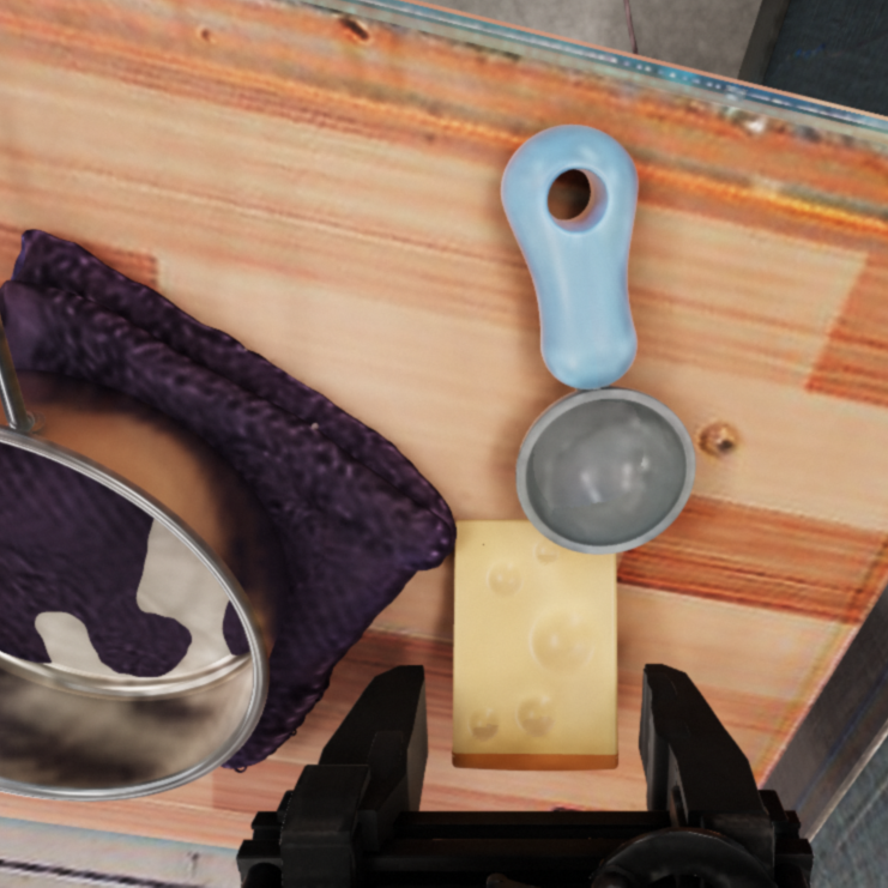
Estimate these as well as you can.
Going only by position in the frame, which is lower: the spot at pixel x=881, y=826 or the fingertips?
the spot at pixel x=881, y=826
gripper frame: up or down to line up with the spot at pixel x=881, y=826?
down
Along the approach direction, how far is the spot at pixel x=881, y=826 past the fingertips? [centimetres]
6.8 cm
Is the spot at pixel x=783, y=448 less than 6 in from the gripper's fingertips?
yes
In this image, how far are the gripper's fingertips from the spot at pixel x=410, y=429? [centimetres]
7.2 cm
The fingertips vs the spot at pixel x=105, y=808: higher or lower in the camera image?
higher
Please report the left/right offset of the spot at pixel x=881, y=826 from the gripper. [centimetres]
right by 12.5 cm
